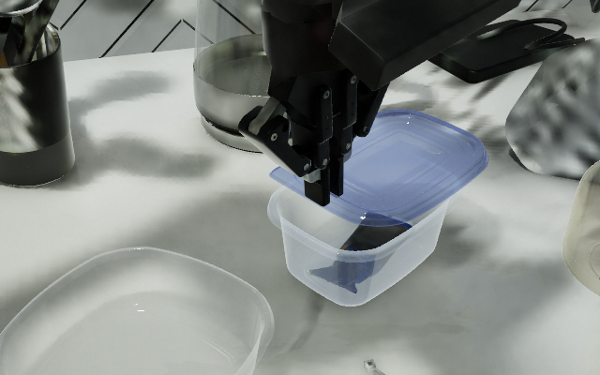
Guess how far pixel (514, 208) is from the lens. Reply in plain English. Its depth is about 29.2 inches.
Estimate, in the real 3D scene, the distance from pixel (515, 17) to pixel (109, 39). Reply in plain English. Approximately 22.2 inches.
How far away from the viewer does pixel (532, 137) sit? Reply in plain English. That's 31.0 inches.
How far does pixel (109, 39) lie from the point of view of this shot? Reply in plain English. Roughly 38.9 inches.
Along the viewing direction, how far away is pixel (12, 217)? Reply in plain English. About 28.3 inches from the camera.
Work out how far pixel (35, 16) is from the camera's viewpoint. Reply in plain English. Around 25.9 inches.
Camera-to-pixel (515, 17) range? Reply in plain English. About 44.5 inches from the camera.
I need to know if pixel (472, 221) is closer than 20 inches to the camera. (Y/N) N.
